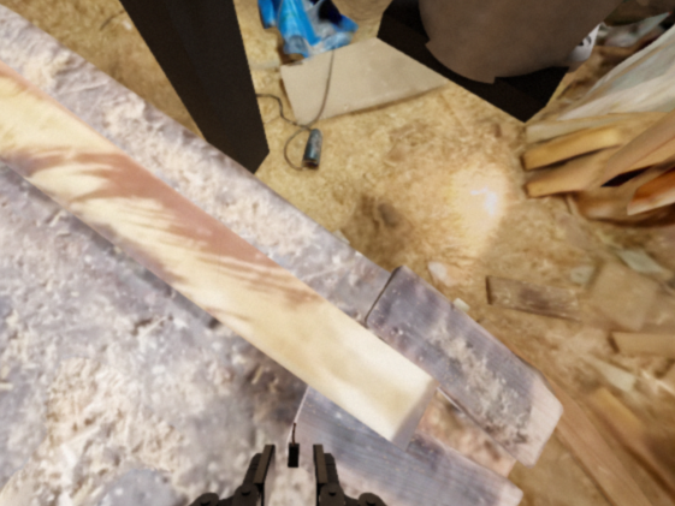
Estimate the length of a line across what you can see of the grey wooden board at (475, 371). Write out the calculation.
Physical size ≈ 17.0 cm
Edge pixels: (382, 289), (549, 437)
Size in pixels = √((549 − 382)² + (437 − 289)²) = 223 px
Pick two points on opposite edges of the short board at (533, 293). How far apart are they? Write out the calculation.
Physical size ≈ 8.5 cm
Edge pixels: (530, 313), (536, 283)
Size in pixels = √((536 − 530)² + (313 − 283)²) = 31 px
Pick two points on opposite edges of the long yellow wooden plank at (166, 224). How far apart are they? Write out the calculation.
Physical size ≈ 4.5 cm
Edge pixels: (139, 263), (186, 198)
Size in pixels = √((186 − 139)² + (263 − 198)²) = 80 px
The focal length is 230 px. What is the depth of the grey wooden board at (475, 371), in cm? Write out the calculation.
Depth = focal length × physical size ÷ size in pixels = 230 × 17.0 ÷ 223 = 17.5 cm
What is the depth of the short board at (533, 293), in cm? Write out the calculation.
Depth = focal length × physical size ÷ size in pixels = 230 × 8.5 ÷ 31 = 63.1 cm
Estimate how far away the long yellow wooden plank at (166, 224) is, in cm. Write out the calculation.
Depth = focal length × physical size ÷ size in pixels = 230 × 4.5 ÷ 80 = 12.9 cm
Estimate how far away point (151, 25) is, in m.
0.413
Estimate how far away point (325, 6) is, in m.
0.790
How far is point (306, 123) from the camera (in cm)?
86.4
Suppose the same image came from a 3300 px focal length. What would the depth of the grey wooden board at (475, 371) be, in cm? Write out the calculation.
Depth = focal length × physical size ÷ size in pixels = 3300 × 17.0 ÷ 223 = 251.6 cm
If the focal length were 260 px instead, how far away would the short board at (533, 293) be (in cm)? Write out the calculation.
Depth = focal length × physical size ÷ size in pixels = 260 × 8.5 ÷ 31 = 71.3 cm
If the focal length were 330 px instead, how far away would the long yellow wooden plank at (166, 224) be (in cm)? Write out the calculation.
Depth = focal length × physical size ÷ size in pixels = 330 × 4.5 ÷ 80 = 18.6 cm
